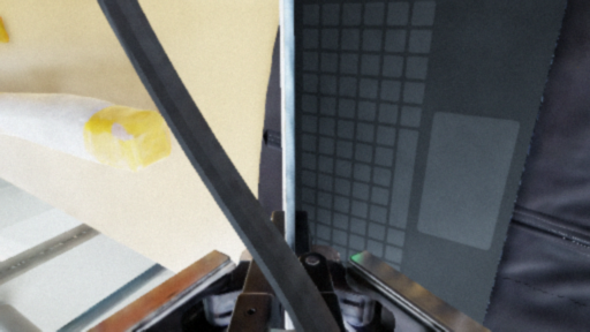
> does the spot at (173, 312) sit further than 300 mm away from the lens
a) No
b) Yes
a
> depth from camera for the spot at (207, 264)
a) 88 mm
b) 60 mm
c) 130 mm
c
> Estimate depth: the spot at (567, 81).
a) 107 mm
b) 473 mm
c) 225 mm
c
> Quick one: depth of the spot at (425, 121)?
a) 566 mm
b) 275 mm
b
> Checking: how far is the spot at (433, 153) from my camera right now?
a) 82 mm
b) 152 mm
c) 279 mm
c
